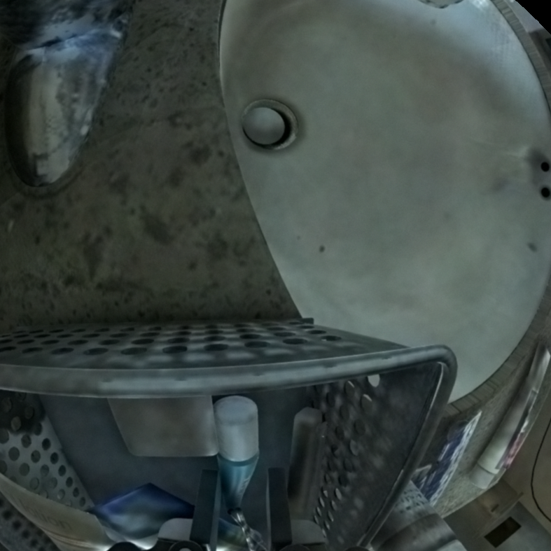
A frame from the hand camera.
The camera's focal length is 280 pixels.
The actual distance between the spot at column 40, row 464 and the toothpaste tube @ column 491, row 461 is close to 365 mm.
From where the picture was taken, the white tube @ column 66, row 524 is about 39 mm away.
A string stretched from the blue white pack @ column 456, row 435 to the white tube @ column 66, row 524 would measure 207 mm.
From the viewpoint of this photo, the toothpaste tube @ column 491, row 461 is 178 mm away.
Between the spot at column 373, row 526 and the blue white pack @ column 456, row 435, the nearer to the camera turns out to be the spot at column 373, row 526.
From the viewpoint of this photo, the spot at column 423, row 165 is 262 mm away.
